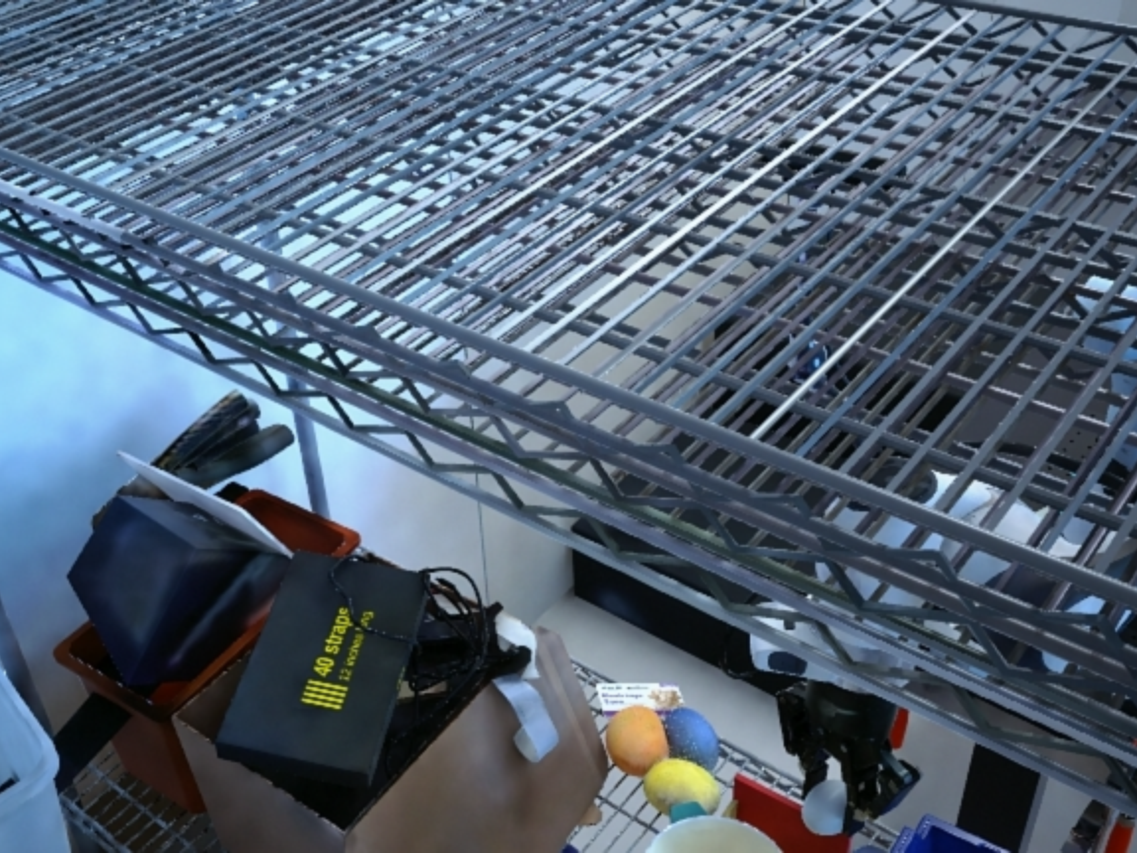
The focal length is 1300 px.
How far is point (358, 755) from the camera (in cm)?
124.7
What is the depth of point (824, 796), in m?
1.138
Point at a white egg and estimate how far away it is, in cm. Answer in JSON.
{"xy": [826, 822], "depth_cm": 112.9}
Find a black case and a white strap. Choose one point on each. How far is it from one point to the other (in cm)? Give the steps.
Black case: at (324, 694), depth: about 129.8 cm
White strap: at (530, 741), depth: about 138.1 cm
Offset across the image: about 22.2 cm
Depth offset = 138.1 - 129.8 = 8.3 cm
Straight-line distance = sqrt(offset across the image^2 + depth offset^2) = sqrt(22.2^2 + 8.3^2) = 23.7 cm
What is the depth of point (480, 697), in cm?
134.7
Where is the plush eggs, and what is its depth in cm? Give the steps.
Position in the image: (656, 741)
Opposite edges: (606, 750), (718, 750)
Size in the image = 718 - 606 = 112 px
True size: about 12.7 cm
Distance = focal length * true size / size in the image = 1300 * 12.7 / 112 = 147.4 cm
